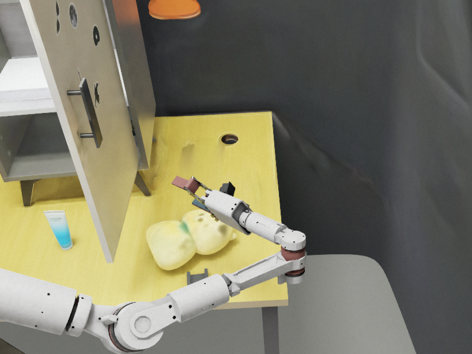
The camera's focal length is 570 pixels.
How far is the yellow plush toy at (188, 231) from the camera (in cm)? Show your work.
Real span: about 10.4 cm
Opposite edges: (182, 215), (197, 253)
Span in pixels = sqrt((197 - 182)^2 + (253 - 215)^2) = 41 px
Depth = focal length * real span / span in pixels = 570 * 10.4 / 41 = 144.6 cm
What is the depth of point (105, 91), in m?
1.26
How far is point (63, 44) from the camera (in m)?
1.02
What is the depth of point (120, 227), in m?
1.35
